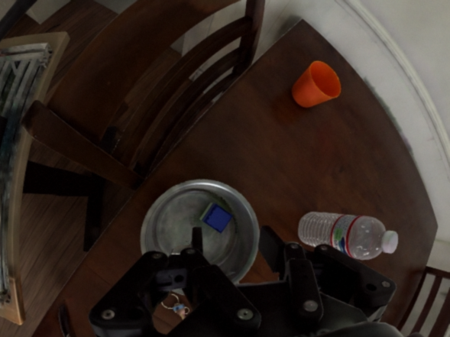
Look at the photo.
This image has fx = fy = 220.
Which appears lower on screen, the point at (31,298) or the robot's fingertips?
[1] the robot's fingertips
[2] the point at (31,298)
[2] the point at (31,298)
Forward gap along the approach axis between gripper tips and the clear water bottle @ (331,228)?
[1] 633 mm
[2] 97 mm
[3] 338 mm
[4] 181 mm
[2] 97 mm
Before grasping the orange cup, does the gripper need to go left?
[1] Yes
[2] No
[2] No
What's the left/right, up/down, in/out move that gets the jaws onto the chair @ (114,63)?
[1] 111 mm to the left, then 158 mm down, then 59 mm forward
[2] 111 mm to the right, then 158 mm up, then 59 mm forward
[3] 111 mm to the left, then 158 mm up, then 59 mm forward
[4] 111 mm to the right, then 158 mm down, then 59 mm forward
[3] 111 mm to the left, then 158 mm up, then 59 mm forward
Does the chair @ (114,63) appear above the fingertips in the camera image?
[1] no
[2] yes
[2] yes
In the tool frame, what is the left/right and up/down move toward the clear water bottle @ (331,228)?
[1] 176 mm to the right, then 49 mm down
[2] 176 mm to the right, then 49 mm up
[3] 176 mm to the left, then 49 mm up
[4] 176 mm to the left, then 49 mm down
[1] 176 mm to the right, then 49 mm down
